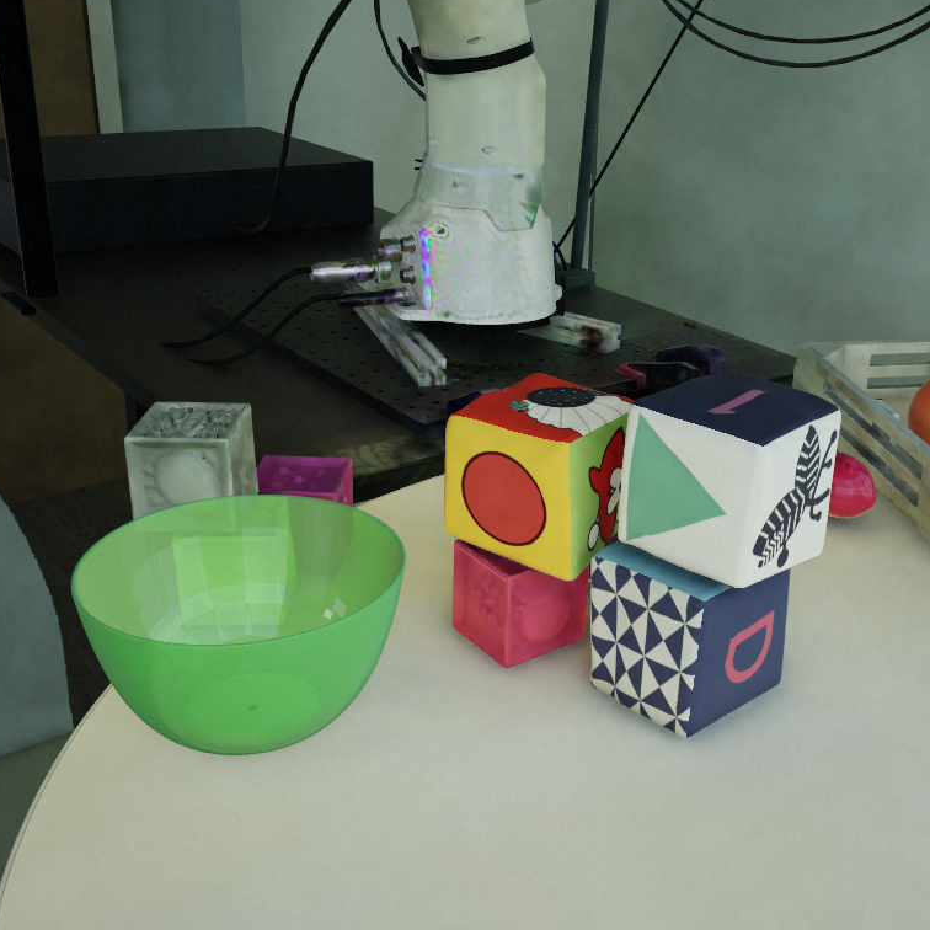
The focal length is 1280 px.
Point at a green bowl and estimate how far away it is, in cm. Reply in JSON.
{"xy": [201, 596], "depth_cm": 67.0}
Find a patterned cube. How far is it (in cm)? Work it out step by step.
Position in the image: (711, 512)
Endpoints: (622, 465), (830, 493)
Size in pixels = √((830 − 622)² + (493 − 465)²) = 210 px
True size ≈ 10.3 cm
Distance from the camera = focal length × true size / size in pixels = 1280 × 10.3 / 210 = 62.8 cm
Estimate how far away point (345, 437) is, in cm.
105.7
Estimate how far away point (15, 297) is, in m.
1.40
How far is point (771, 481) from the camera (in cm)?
58.4
